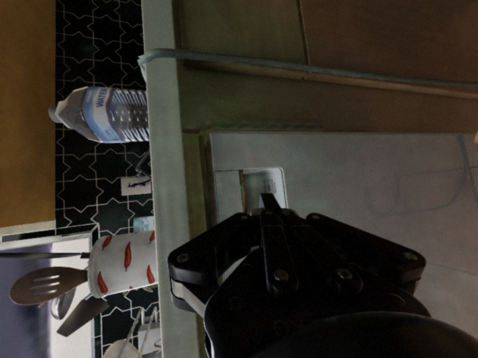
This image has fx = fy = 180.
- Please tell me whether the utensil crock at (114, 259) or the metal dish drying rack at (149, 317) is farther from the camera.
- the metal dish drying rack
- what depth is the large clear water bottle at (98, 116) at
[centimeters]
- 46cm
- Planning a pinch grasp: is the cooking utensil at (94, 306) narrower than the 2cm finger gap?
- no
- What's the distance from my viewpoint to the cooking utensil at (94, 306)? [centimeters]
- 39cm
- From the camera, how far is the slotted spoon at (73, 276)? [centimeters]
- 37cm
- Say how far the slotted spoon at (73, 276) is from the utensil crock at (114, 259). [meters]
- 0.08m
